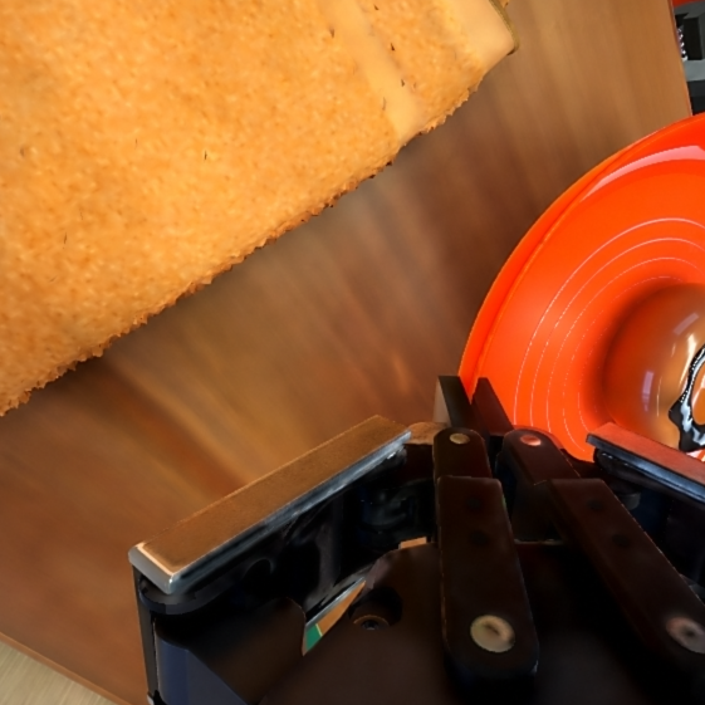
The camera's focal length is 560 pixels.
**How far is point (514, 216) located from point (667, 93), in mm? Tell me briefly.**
About 89 millimetres apart.

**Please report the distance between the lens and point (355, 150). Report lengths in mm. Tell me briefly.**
About 155 millimetres from the camera.

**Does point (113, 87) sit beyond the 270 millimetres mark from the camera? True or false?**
false

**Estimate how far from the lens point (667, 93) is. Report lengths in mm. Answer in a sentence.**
Its depth is about 230 millimetres.

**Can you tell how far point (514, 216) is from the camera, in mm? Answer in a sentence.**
That's 221 millimetres.

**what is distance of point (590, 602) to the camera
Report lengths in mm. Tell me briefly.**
Depth: 82 millimetres.

